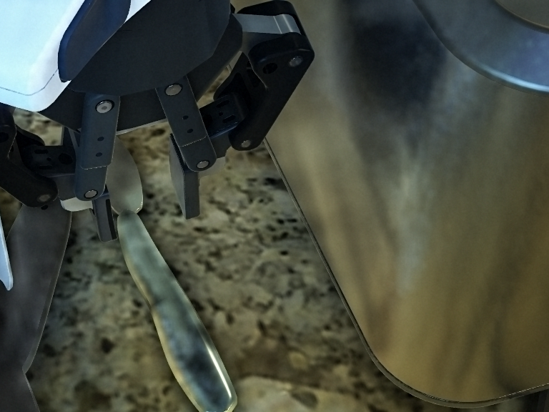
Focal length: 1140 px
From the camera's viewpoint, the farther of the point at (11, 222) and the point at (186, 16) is the point at (11, 222).
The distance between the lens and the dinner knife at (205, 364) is 46.9 cm.
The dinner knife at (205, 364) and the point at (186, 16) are 17.2 cm apart.
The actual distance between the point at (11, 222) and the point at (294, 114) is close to 14.2 cm.
